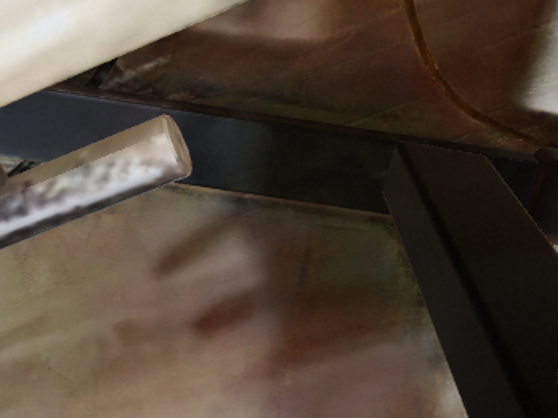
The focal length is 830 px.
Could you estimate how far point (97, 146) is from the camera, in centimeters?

Maybe 14.7 centimeters.

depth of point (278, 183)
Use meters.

The depth is 0.768 meters.

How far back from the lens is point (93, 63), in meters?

0.101 meters.

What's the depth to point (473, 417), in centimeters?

About 45.9 centimeters from the camera.

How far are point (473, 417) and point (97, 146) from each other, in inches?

About 14.3 inches.

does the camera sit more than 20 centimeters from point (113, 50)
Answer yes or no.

No

